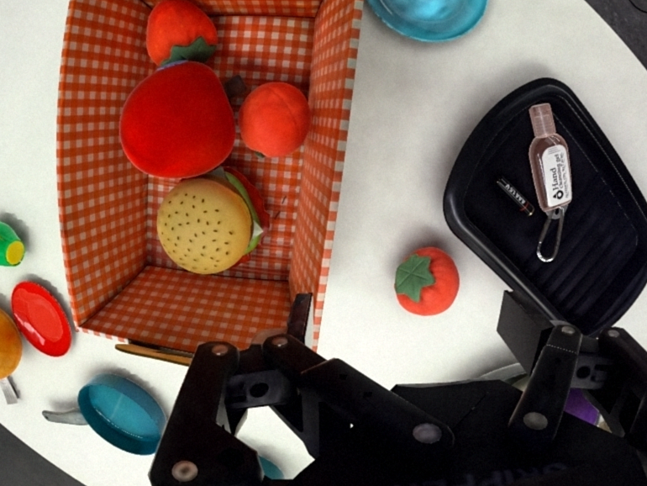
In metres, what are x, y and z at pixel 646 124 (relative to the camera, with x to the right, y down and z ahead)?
(0.321, -0.115, 0.255)

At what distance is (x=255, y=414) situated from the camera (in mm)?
364

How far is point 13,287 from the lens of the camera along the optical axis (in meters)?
0.331

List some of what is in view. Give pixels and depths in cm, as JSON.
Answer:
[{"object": "red plush fruit", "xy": [167, 31], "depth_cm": 19.8}, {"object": "large red plush toy", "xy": [185, 112], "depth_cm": 19.4}, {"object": "toy hamburger", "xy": [217, 208], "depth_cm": 22.3}, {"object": "red toy fruit", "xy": [435, 285], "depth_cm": 26.0}]

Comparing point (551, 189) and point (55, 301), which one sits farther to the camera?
point (55, 301)

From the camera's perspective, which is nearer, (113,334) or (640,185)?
(113,334)

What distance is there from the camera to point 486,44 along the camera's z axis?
24.7cm

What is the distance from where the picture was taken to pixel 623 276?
29.3 centimetres

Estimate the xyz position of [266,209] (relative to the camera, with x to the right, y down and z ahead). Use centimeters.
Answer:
(-4.4, -2.6, 28.6)

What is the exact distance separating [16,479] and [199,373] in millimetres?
1191

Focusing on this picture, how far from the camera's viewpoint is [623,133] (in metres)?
0.261

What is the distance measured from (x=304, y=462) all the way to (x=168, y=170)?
0.358m

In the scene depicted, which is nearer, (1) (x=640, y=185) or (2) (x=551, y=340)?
(2) (x=551, y=340)

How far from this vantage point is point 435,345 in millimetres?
331

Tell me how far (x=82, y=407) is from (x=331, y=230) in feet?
1.286

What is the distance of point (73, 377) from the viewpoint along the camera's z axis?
366 millimetres

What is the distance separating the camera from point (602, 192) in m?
0.276

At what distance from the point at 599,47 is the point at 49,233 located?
56.2 cm
